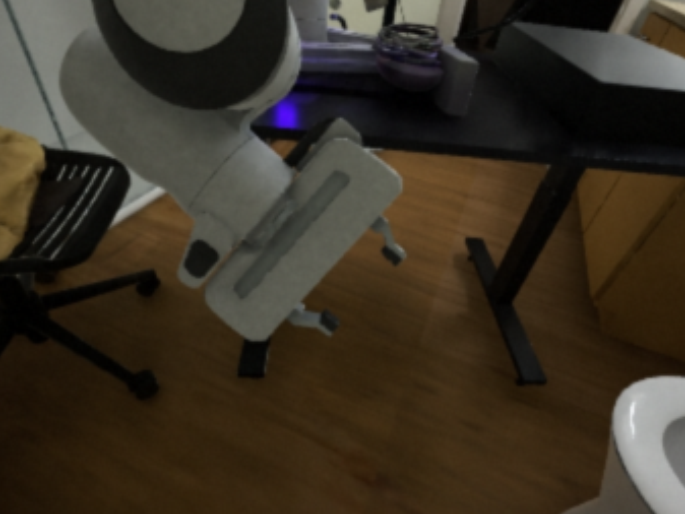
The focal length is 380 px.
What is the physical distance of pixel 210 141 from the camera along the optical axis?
0.940 feet

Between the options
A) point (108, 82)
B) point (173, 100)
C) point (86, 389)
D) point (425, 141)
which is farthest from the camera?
point (86, 389)

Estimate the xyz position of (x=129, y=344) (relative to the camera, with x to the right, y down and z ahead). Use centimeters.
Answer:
(-60.0, 24.5, 110.3)

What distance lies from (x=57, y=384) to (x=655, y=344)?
1.758m

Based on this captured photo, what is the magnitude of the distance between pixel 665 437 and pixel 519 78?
743 millimetres

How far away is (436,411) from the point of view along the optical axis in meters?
1.031

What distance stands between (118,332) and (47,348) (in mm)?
171

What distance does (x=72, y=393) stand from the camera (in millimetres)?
987

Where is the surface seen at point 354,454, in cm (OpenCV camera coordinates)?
(3.1, 47.3, 93.4)

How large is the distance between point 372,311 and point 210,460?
2.025ft

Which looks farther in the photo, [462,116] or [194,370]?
[194,370]

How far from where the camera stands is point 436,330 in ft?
4.053

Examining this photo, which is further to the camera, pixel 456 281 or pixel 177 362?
pixel 456 281

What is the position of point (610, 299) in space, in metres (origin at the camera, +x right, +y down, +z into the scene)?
(0.855, 0.135, 1.201)

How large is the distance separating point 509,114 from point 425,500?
0.834 meters

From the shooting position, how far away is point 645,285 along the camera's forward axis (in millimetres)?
1129

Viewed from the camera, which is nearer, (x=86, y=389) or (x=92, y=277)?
(x=86, y=389)

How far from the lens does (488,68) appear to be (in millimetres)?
892

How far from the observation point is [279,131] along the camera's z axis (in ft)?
1.784

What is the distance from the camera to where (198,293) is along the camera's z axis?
126.2cm

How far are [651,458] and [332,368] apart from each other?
2.371 feet

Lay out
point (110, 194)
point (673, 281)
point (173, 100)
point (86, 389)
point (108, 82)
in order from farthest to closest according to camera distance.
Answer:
point (673, 281) > point (86, 389) > point (110, 194) > point (108, 82) > point (173, 100)

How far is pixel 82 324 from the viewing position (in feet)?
3.737
